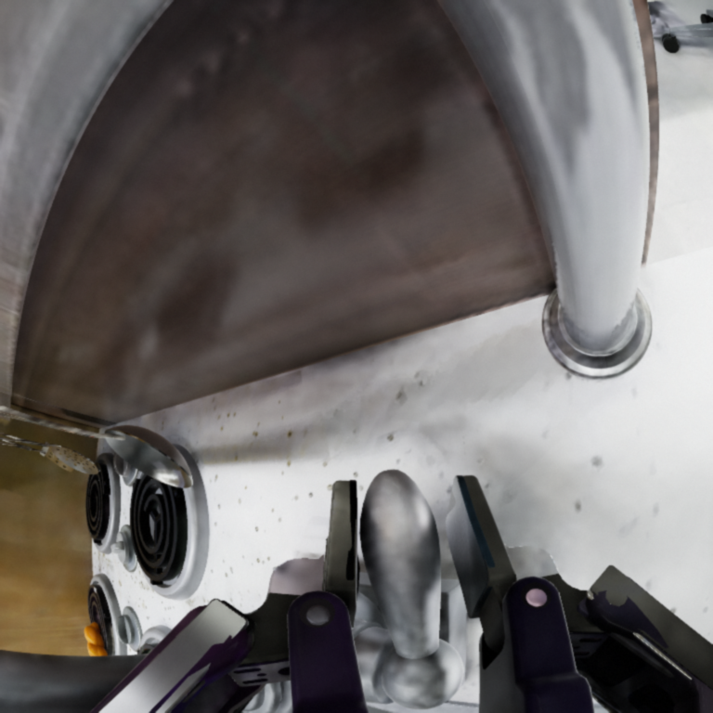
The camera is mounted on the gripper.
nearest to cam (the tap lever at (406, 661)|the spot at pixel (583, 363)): tap lever at (406, 661)
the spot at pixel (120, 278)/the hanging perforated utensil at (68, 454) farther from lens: hanging perforated utensil at (68, 454)
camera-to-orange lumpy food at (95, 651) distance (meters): 0.23
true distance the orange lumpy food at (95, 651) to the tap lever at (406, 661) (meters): 0.44
